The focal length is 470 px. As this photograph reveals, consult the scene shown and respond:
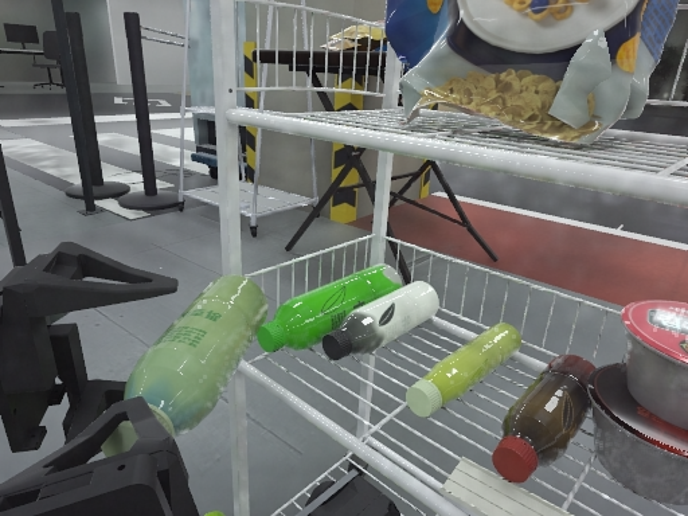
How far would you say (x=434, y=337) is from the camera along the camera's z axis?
1304 mm

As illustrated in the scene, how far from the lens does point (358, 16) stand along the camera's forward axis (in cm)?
192.5

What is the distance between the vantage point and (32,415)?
0.307 meters

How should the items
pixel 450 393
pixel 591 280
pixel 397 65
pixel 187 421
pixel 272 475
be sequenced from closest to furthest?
pixel 187 421
pixel 450 393
pixel 397 65
pixel 272 475
pixel 591 280

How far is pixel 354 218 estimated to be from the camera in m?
2.267

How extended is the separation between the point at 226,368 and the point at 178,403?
4.3 centimetres

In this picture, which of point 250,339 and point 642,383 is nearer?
point 250,339

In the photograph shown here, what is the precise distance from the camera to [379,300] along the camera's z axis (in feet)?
1.873

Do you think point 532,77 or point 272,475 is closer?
point 532,77

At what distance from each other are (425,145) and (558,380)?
0.891ft

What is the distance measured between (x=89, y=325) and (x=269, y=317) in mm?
483

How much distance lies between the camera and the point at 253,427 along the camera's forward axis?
94.9 centimetres

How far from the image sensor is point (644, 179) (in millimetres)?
222

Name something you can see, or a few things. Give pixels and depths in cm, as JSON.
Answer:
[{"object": "white bottle", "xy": [389, 325], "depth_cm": 54.4}, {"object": "pale green plastic bottle", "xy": [191, 371], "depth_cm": 26.3}, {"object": "folding table", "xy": [458, 207], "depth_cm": 189.2}, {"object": "white rack", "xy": [426, 147], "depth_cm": 29.5}, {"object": "light green bottle", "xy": [462, 374], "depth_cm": 46.8}, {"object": "noodle bowl", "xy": [621, 422], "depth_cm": 36.6}]

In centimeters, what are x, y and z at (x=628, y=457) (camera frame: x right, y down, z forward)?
(22.5, 15.8, 37.4)

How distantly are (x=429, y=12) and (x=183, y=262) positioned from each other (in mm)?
1478

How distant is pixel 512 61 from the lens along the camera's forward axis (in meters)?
0.350

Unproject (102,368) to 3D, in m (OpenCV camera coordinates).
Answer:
(-0.566, 0.260, 1.106)
